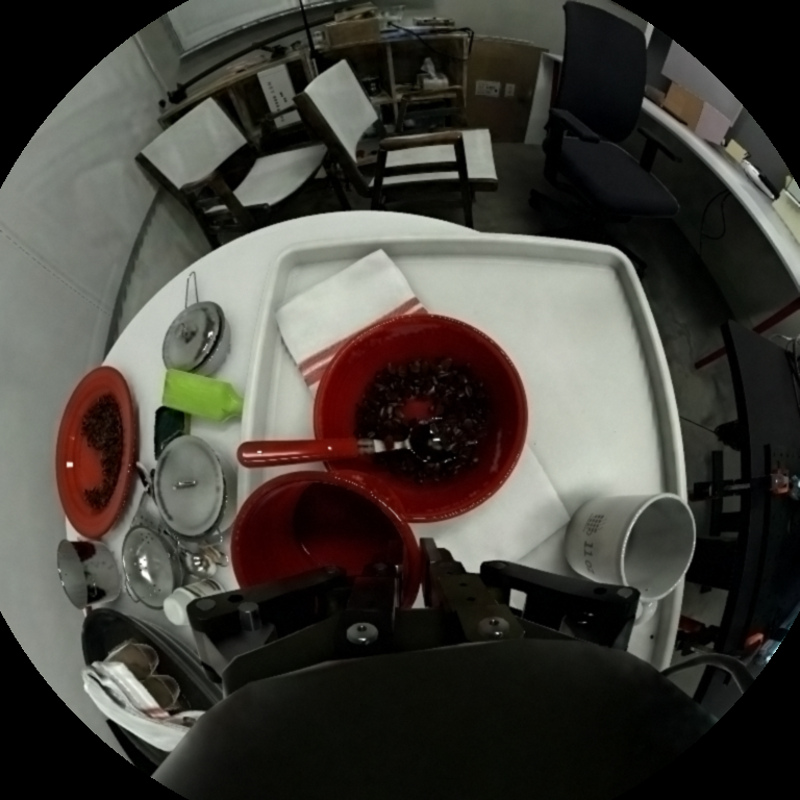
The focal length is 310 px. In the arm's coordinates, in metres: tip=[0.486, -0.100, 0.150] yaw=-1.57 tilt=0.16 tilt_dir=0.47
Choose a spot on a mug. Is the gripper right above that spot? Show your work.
Mug: at (653, 557)
Where the gripper would land: (415, 527)
Gap right in the picture ~ 0.209 m
Gap up in the picture ~ -0.044 m
Picture right, in the arm's axes = (cos(yaw), sin(yaw)) = (cos(-1.57), sin(-1.57)) = (0.001, -1.000)
Picture up, in the arm's axes = (-sin(yaw), cos(yaw)) = (1.000, 0.001)
Move = gap right * picture right + gap up * picture up = 0.209 * (0.001, -1.000) + (-0.044) * (1.000, 0.001) = (-0.044, -0.209) m
New position = tip + move = (0.486, -0.100) + (-0.044, -0.209) = (0.442, -0.309) m
Distance to move = sqrt((-0.044)**2 + (-0.209)**2) = 0.214 m
Lined up (within 0.02 m)? 0.214 >= 0.02, so no
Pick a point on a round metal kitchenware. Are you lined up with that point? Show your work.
Round metal kitchenware: at (197, 324)
Where the gripper would land: (415, 527)
Gap right in the picture ~ -0.251 m
Gap up in the picture ~ 0.203 m
Picture right, in the arm's axes = (cos(yaw), sin(yaw)) = (cos(-1.57), sin(-1.57)) = (0.001, -1.000)
Picture up, in the arm's axes = (-sin(yaw), cos(yaw)) = (1.000, 0.001)
Move = gap right * picture right + gap up * picture up = -0.251 * (0.001, -1.000) + 0.203 * (1.000, 0.001) = (0.203, 0.251) m
New position = tip + move = (0.486, -0.100) + (0.203, 0.251) = (0.689, 0.151) m
Distance to move = sqrt(0.203**2 + 0.251**2) = 0.323 m
Lined up (within 0.02 m)? 0.323 >= 0.02, so no
